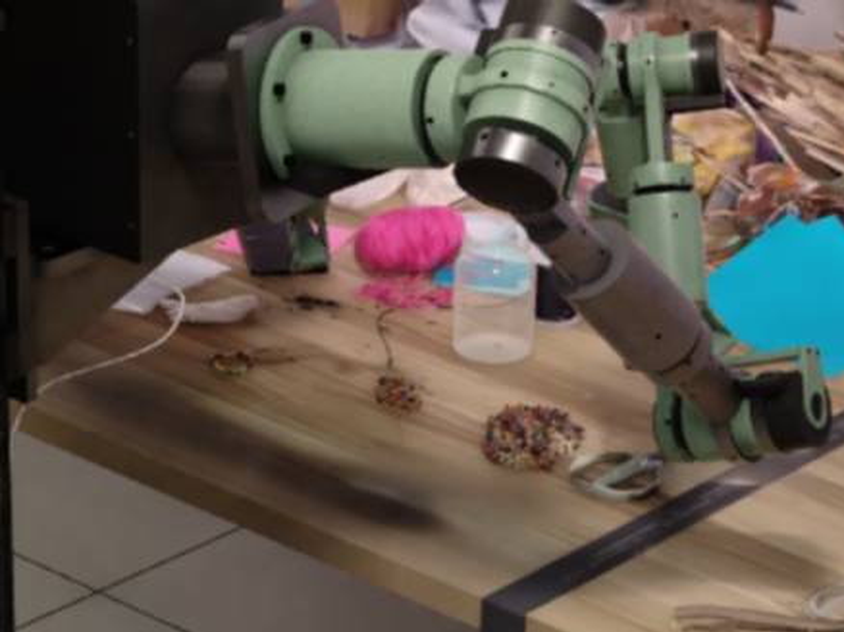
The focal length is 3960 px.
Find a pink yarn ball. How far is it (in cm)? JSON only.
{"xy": [405, 228], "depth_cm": 400.8}
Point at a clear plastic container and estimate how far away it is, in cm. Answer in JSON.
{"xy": [480, 305], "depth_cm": 380.6}
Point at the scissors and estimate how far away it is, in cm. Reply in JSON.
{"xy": [650, 465], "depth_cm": 361.3}
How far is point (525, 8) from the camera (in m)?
3.040
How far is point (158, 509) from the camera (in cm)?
520.3
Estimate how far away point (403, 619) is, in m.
4.938
